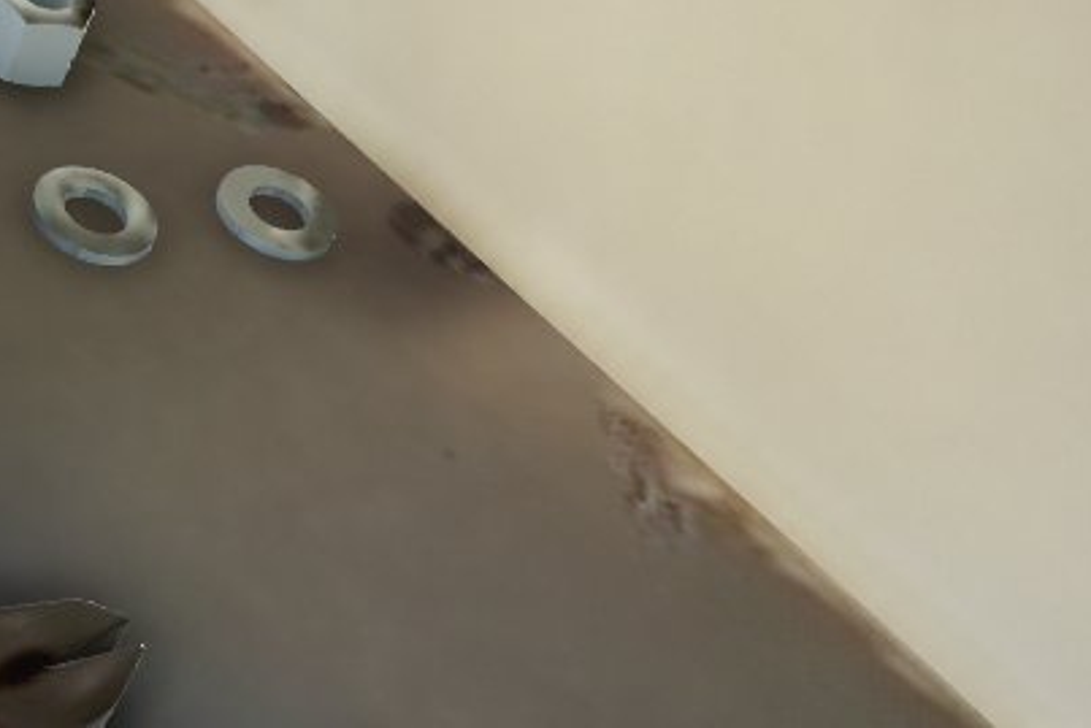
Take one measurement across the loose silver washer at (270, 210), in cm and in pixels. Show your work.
Actual size ~ 2.3 cm
Edge pixels: (219, 184), (332, 241)
Size in pixels = sqrt((332 - 219)**2 + (241 - 184)**2) = 127 px
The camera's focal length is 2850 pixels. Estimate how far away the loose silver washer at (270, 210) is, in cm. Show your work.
Distance = focal length * actual size / size in pixels = 2850 * 2.3 / 127 = 51.6 cm
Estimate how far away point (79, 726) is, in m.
0.397
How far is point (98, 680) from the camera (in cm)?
40.5
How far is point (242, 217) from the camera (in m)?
0.515
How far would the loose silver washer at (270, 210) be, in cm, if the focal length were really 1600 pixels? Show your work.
Distance = focal length * actual size / size in pixels = 1600 * 2.3 / 127 = 29.0 cm
